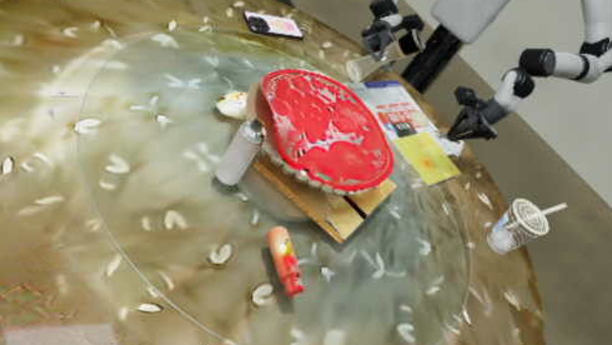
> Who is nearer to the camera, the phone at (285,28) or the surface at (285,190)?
The surface at (285,190).
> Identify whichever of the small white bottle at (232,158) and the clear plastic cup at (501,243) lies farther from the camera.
The clear plastic cup.
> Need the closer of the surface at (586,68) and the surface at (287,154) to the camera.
The surface at (287,154).
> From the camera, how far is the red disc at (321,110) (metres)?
1.207 m.
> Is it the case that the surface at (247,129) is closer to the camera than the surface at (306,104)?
Yes.
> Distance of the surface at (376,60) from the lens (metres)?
1.387 m.
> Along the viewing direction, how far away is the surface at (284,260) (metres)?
0.983 m.
